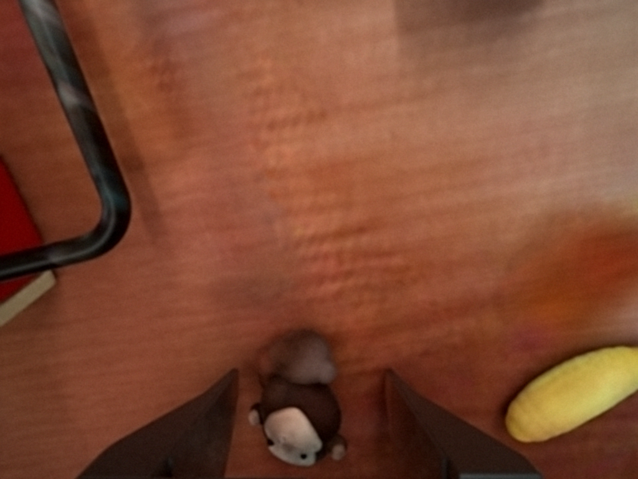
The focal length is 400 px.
Prompt: How far away does the brown toy monkey at <305, 358> sit from the point where this was shot? Answer in cm. Roughly is fine. Number only.
Response: 15

Prompt: what is distance between the yellow toy banana at <549, 396> and the brown toy monkey at <305, 358>
Answer in cm. Roughly is fine. Number only.
Response: 10

Prompt: Depth estimate for point <575, 149>, please. Answer in cm. Roughly is fine. Number only.
Response: 14

Prompt: distance from camera to the yellow toy banana at <549, 396>? Answer in cm. Roughly is fine. Number only.
Response: 16

Prompt: Depth-wise, which is further back, point <32, 415> or point <161, 43>?
Response: point <32, 415>

